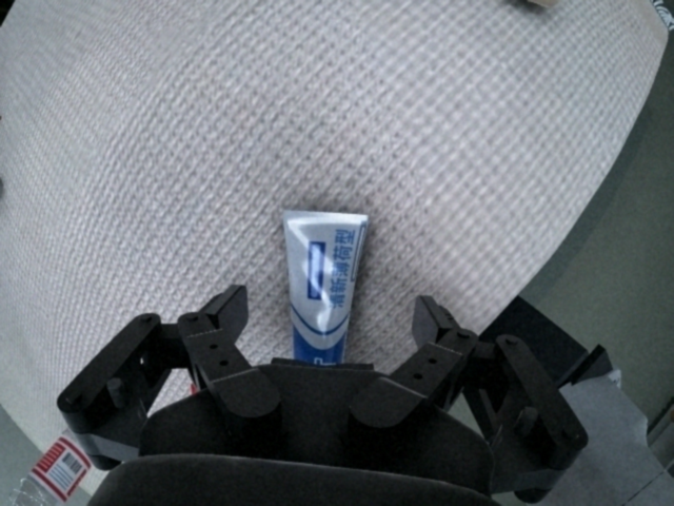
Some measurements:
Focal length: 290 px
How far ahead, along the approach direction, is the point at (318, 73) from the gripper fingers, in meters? about 0.04 meters
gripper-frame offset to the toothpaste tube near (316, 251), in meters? 0.01 meters left, 0.02 meters up and 0.03 meters forward
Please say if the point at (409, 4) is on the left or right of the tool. right
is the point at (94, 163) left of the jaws yes
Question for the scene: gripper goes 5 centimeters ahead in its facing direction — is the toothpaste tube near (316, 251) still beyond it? no
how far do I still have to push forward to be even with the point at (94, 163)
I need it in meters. about 0.04 meters
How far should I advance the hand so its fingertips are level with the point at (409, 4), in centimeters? about 4 centimeters
